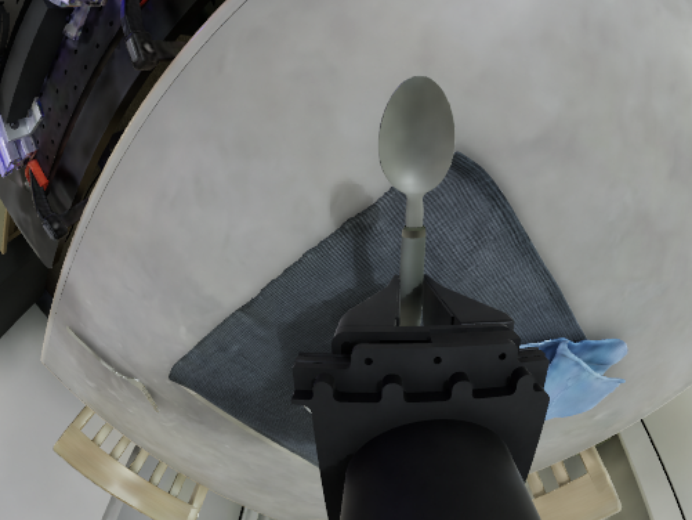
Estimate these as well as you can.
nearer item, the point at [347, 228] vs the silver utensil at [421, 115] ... The silver utensil at [421, 115]
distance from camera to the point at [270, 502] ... 0.64 meters
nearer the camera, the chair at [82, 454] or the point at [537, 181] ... The point at [537, 181]
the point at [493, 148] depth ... 0.20 meters
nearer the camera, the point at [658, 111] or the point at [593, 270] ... The point at [658, 111]
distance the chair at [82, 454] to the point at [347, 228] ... 0.91 meters
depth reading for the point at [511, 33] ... 0.16 meters
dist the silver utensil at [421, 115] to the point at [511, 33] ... 0.12 meters
